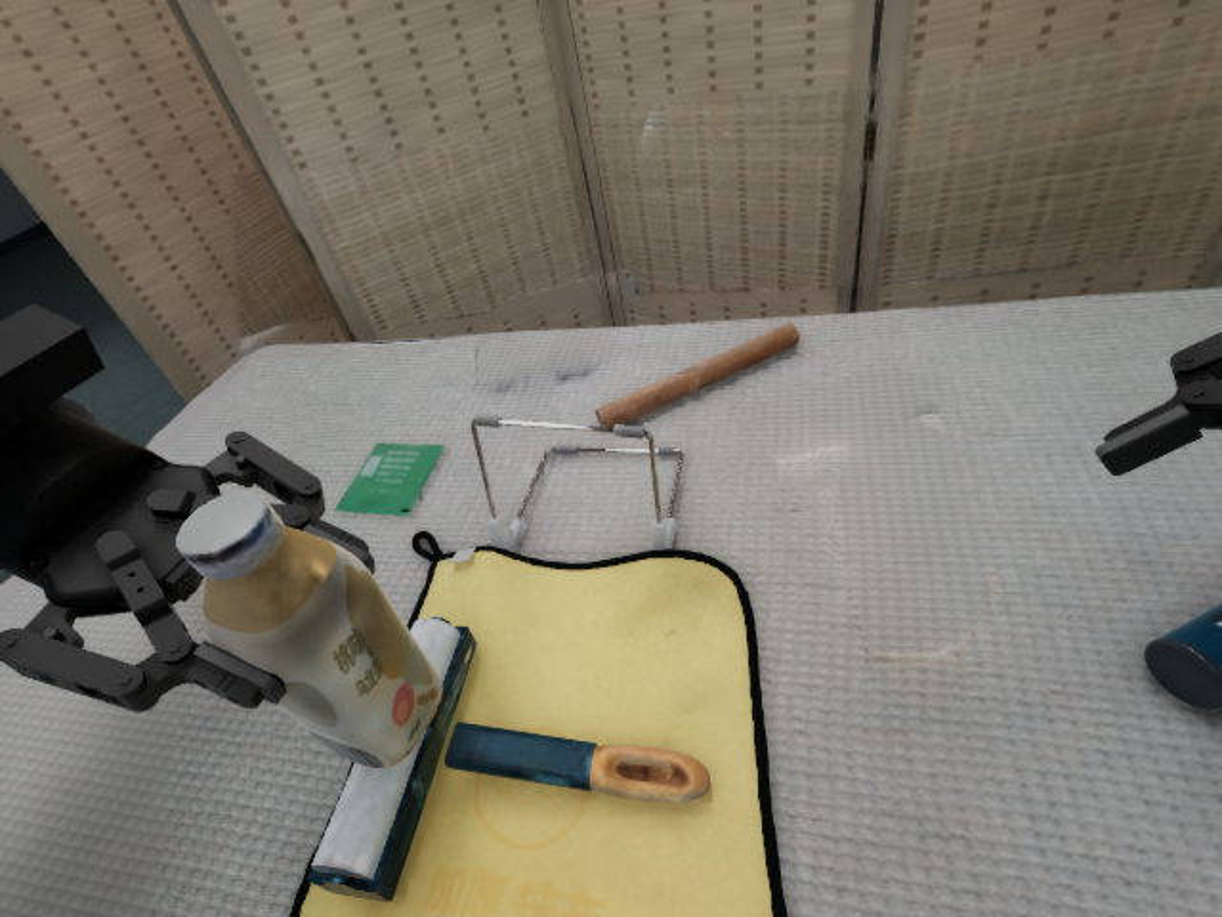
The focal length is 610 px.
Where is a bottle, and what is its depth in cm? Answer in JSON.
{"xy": [369, 719], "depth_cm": 30.4}
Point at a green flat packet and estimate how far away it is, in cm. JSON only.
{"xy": [400, 476], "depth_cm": 63.2}
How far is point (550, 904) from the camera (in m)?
0.339
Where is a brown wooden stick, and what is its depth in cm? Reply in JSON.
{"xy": [625, 409], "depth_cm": 61.3}
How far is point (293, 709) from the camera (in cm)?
29.7
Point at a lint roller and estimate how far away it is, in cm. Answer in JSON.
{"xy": [661, 774], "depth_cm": 36.8}
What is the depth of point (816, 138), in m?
0.820
